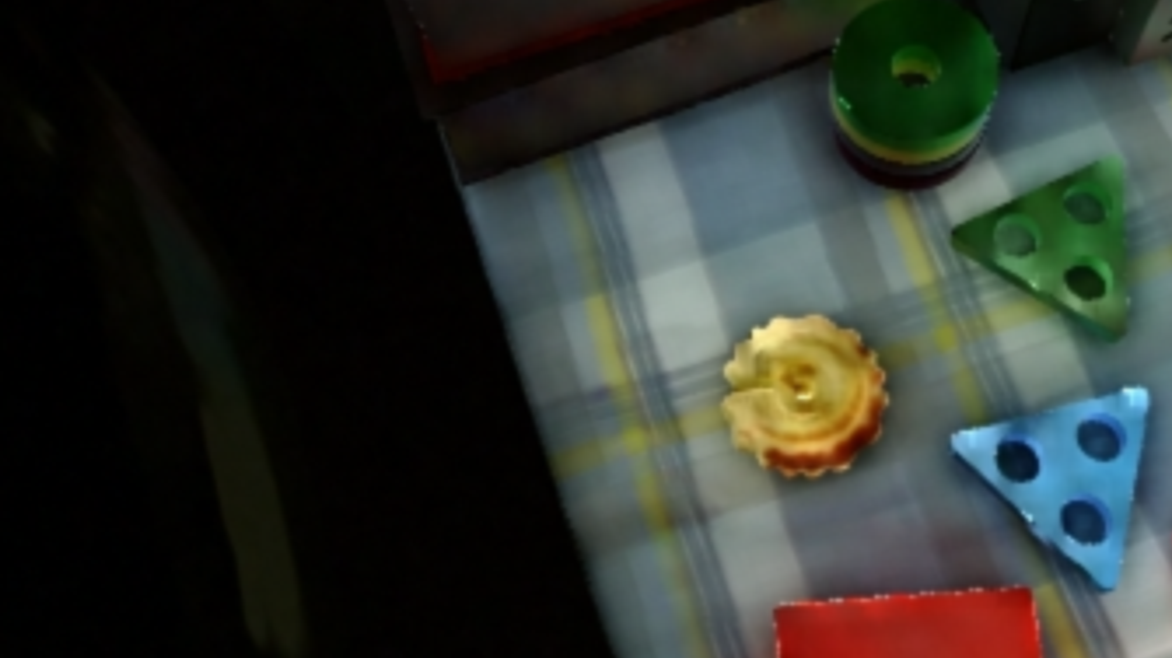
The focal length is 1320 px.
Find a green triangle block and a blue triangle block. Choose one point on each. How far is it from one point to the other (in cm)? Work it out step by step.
Green triangle block: at (1058, 246), depth ≈ 35.6 cm
Blue triangle block: at (1044, 439), depth ≈ 33.7 cm
Offset across the image ≈ 5.0 cm
Depth offset = 35.6 - 33.7 = 1.9 cm
Straight-line distance = √(offset across the image² + depth offset²) = √(5.0² + 1.9²) = 5.3 cm
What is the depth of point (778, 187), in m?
0.38
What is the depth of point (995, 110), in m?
0.38
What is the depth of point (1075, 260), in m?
0.36
